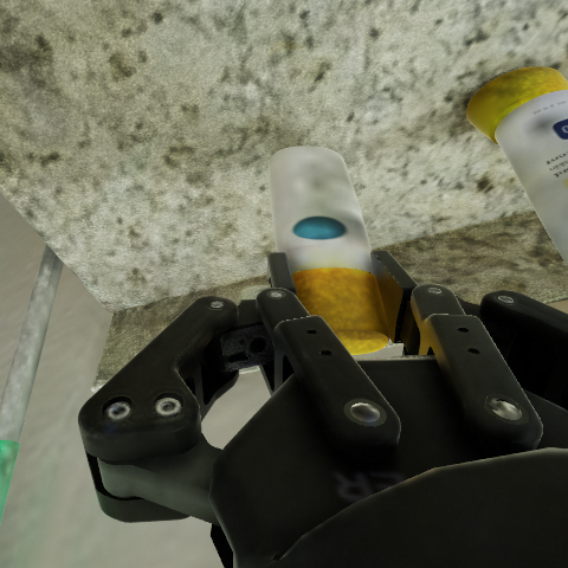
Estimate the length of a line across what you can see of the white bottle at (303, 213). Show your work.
Actual span ≈ 3.9 cm
Opposite edges: (272, 217), (359, 208)
Span in the image = √((359 - 272)² + (217 - 208)²) = 87 px
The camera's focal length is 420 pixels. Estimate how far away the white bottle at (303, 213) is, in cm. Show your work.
Distance = focal length × actual span / span in the image = 420 × 3.9 / 87 = 18.8 cm
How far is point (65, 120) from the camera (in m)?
0.252
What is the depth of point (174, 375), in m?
0.093
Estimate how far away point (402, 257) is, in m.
0.303
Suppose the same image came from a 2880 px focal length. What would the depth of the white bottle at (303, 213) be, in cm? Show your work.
Distance = focal length × actual span / span in the image = 2880 × 3.9 / 87 = 129.1 cm
